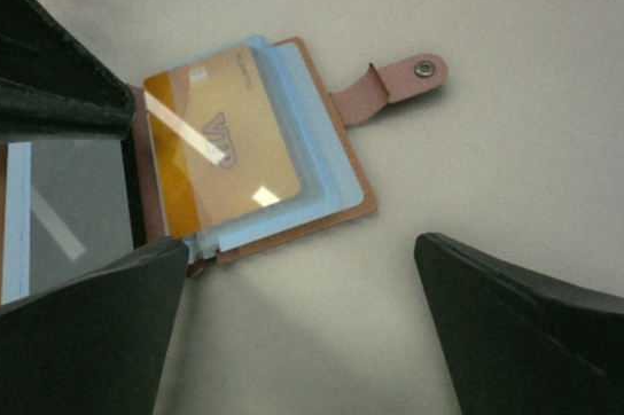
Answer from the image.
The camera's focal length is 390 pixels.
Q1. Under 6 cm from my fingertips to the card at [169, 136]? Return JSON.
A1. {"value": false}

Q2. What is the remaining forward travel for the fingers to reach the card holder at [282, 116]? Answer in centimetres. Round it. Return JSON.
A2. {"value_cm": 5}

Q3. How far in the gripper's pointing direction does the point at [406, 49] lie beyond the fingertips? Answer in centimetres. Round it. Return JSON.
A3. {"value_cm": 10}

Q4. The point at [406, 49]: left or right of the hand? Return JSON.
A4. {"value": "right"}

